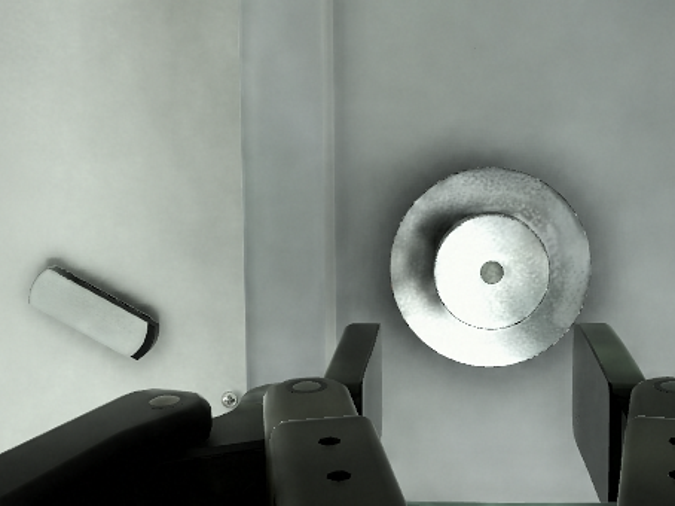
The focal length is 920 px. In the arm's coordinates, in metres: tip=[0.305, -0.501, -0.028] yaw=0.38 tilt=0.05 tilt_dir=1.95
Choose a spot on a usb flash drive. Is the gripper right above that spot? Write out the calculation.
Usb flash drive: pixel (106, 313)
Where the gripper would land: (473, 341)
Error right in the picture ≈ -0.147 m
Error up in the picture ≈ -0.031 m (measured parallel to the ground, though from here the point appears above the landing spot)
Picture right, in the arm's axes = (cos(yaw), sin(yaw)) = (cos(0.38), sin(0.38)) = (0.929, 0.371)
Picture up, in the arm's axes = (-sin(yaw), cos(yaw)) = (-0.371, 0.929)
Move = error right × picture right + error up × picture up = -0.147 × (0.929, 0.371) + (-0.031) × (-0.371, 0.929) = (-0.125, -0.083) m
Goal = tip + move = (0.305, -0.501) + (-0.125, -0.083) = (0.180, -0.584) m
Distance to move = √((-0.125)² + (-0.083)²) = 0.150 m
Lined up (within 0.02 m)? 0.150 ≥ 0.02, so no
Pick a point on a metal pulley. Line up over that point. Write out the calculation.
Metal pulley: pixel (476, 267)
Where the gripper would land: (473, 341)
Error right in the picture ≈ 0.001 m
Error up in the picture ≈ 0.018 m
Picture right, in the arm's axes = (cos(yaw), sin(yaw)) = (cos(0.38), sin(0.38)) = (0.929, 0.371)
Picture up, in the arm's axes = (-sin(yaw), cos(yaw)) = (-0.371, 0.929)
Move = error right × picture right + error up × picture up = 0.001 × (0.929, 0.371) + 0.018 × (-0.371, 0.929) = (-0.006, 0.017) m
Goal = tip + move = (0.305, -0.501) + (-0.006, 0.017) = (0.299, -0.484) m
Distance to move = √((-0.006)² + 0.017²) = 0.018 m
Lined up to begin with (within 0.02 m)? 0.018 < 0.02, so yes
